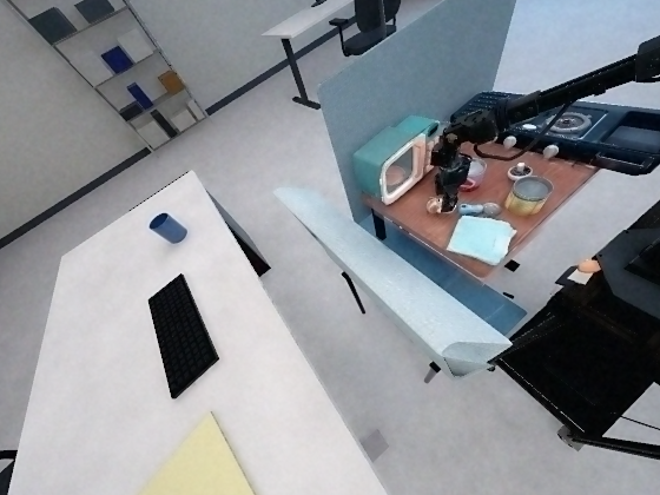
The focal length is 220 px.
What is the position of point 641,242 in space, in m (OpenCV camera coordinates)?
(0.579, -0.008, 0.430)

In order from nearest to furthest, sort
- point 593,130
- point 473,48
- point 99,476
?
point 99,476 → point 593,130 → point 473,48

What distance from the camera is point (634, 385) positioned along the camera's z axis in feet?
2.29

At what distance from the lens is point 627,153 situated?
0.49 metres

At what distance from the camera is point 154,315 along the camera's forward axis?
653 millimetres

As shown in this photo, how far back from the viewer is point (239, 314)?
59.7cm

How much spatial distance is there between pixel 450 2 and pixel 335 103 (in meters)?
0.36

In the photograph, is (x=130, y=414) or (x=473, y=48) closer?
(x=130, y=414)

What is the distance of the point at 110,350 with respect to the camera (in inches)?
25.56

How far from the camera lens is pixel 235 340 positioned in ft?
1.82

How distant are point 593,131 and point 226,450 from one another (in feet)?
3.47

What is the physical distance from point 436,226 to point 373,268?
249mm

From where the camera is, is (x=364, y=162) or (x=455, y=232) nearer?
(x=455, y=232)

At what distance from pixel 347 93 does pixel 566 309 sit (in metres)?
0.63

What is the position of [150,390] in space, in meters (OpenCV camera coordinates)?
(-0.454, 0.362, 0.539)

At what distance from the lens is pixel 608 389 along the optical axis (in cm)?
70.6

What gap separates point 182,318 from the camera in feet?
2.06
